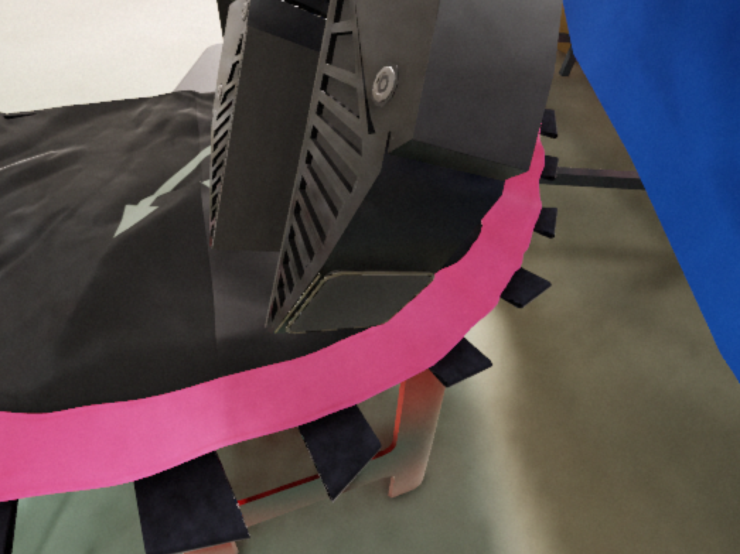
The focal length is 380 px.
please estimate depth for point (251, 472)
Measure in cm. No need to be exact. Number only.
64
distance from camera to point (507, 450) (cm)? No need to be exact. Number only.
71
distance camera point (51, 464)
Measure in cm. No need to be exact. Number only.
16
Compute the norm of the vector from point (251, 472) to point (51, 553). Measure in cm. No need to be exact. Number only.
27
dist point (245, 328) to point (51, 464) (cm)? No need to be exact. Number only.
9
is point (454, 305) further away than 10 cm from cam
yes
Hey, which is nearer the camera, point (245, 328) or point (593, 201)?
point (245, 328)
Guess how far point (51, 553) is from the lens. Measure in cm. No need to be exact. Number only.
56
